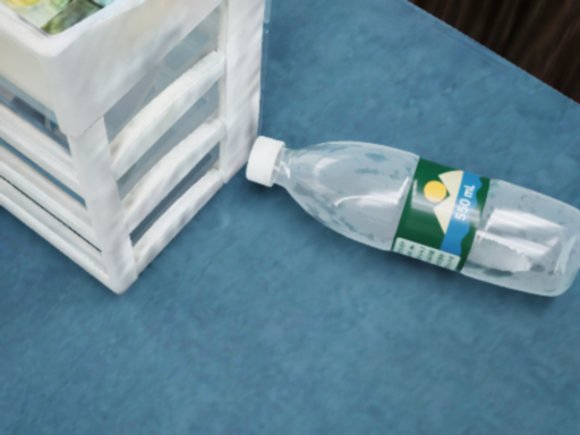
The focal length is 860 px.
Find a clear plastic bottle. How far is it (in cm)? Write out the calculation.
Position in the image: (497, 225)
Edge pixels: (413, 257), (442, 164)
Apparent size = √((442 - 413)² + (257 - 164)²) = 97 px
Real size ≈ 6.3 cm
Distance = focal length · real size / apparent size = 860 · 6.3 / 97 = 55.9 cm
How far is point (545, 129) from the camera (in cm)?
64.5
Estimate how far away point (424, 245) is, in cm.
55.0
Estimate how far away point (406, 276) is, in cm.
58.5
